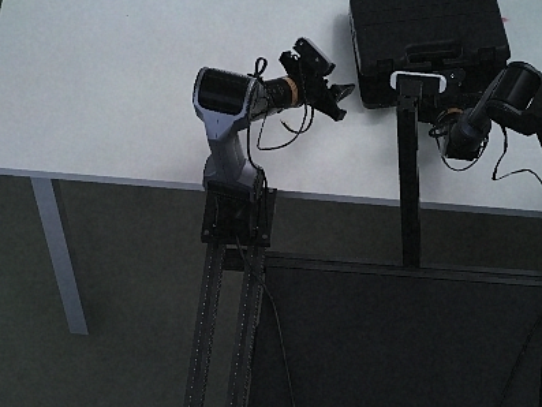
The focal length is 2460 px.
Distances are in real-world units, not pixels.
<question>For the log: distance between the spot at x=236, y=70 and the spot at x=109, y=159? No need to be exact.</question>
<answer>Estimated: 0.3 metres.</answer>
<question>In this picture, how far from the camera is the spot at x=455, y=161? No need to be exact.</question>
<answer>The camera is 4.4 metres from the spot at x=455, y=161.</answer>
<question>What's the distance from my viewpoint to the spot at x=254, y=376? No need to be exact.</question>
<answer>Somewhere near 4.3 metres.</answer>
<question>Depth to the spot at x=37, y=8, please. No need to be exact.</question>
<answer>Roughly 4.6 metres.</answer>
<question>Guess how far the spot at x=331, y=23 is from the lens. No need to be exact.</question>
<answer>That's 4.6 metres.</answer>
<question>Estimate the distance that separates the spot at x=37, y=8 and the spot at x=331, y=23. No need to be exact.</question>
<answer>Somewhere around 0.6 metres.</answer>
